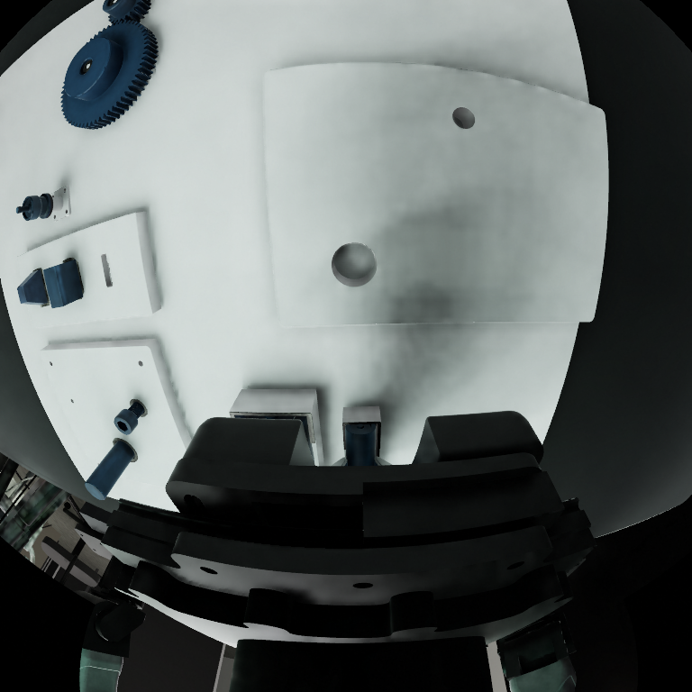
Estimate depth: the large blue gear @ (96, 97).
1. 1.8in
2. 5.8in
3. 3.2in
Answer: 3
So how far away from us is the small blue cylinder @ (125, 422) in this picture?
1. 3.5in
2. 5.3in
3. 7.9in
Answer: 2
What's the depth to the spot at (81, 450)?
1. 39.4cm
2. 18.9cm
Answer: 2
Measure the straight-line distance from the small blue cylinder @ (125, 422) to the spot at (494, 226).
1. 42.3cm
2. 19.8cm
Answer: 2
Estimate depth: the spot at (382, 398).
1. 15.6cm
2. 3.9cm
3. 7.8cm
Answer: 1
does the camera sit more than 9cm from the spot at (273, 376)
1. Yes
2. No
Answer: 1
